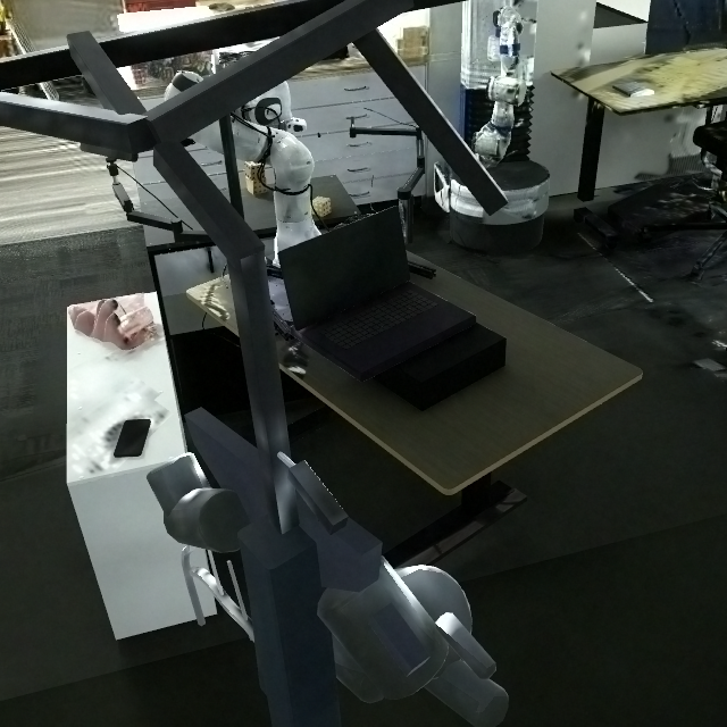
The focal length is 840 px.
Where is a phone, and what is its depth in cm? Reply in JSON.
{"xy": [136, 428], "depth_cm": 224.4}
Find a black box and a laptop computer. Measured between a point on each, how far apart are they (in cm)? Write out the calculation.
Black box: pixel (452, 374), depth ≈ 208.3 cm
Laptop computer: pixel (373, 299), depth ≈ 231.1 cm
Gap in the image plane ≈ 28.0 cm
Depth gap = 231.1 − 208.3 = 22.8 cm
Distance = √(gap in the image plane² + depth gap²) = √(28.0² + 22.8²) = 36.1 cm
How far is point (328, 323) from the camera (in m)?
2.22
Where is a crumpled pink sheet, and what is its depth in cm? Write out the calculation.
Location: (114, 320)
Edges: (79, 331), (153, 318)
Size in the image = √((153 − 79)² + (331 − 318)²) = 75 px
Actual size ≈ 23.9 cm
Depth = focal length × actual size / size in the image = 840 × 23.9 / 75 = 267.7 cm
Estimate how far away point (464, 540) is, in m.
2.59
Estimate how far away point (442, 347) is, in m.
2.15
